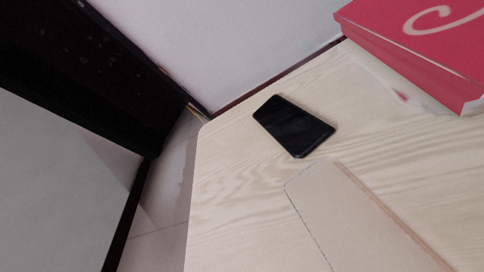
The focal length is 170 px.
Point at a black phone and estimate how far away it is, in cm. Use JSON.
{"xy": [293, 134], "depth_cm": 31.1}
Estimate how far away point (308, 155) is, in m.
0.28
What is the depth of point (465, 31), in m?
0.19
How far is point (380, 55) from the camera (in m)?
0.29
